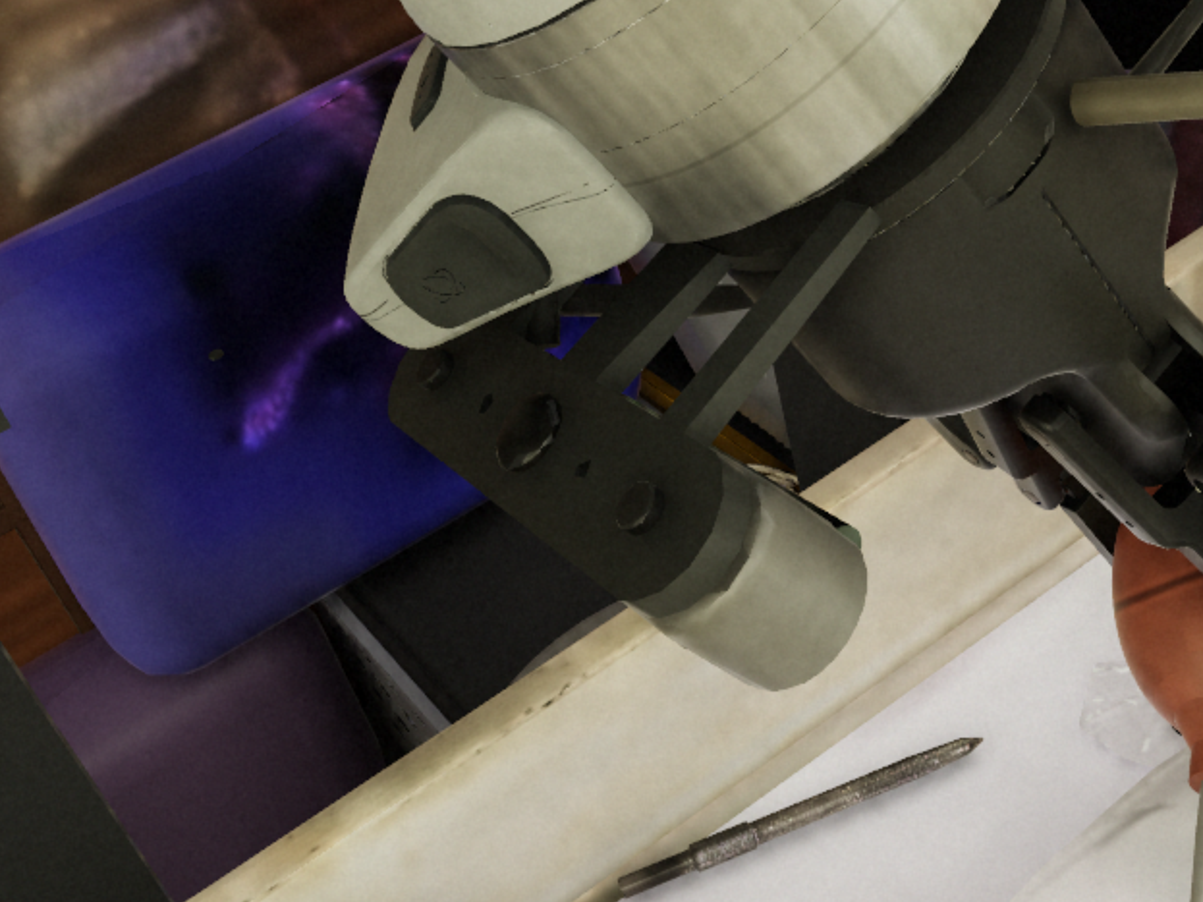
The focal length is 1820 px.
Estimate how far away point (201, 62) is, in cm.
132.9
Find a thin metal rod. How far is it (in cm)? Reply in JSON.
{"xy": [867, 783], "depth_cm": 69.1}
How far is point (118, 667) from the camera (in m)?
1.424
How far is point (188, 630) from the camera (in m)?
1.362
